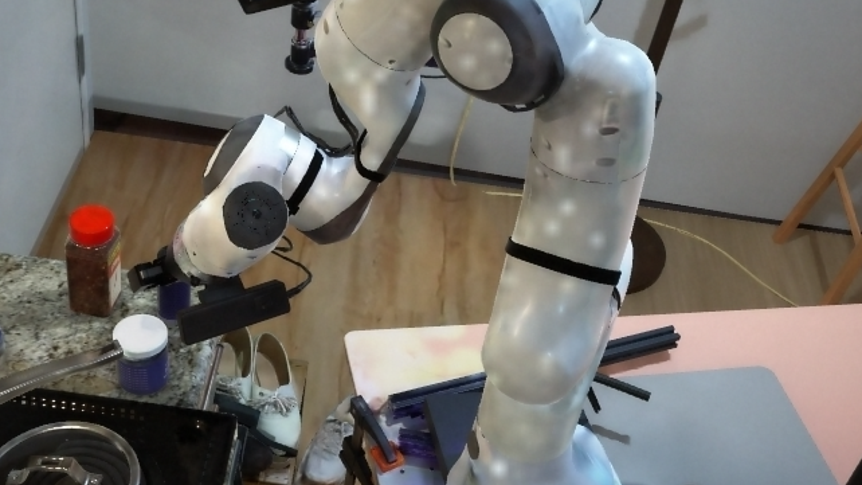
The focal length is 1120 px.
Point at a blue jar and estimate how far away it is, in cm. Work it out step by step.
Pixel: (152, 380)
Opposite edges: (118, 380), (169, 365)
Size in pixels = sqrt((169 - 118)^2 + (380 - 365)^2) = 53 px
Actual size: about 6.6 cm
Distance from the camera = focal length * actual size / size in pixels = 1120 * 6.6 / 53 = 139.5 cm
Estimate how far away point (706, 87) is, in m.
3.00
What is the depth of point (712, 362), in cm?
168.1
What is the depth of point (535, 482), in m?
1.27
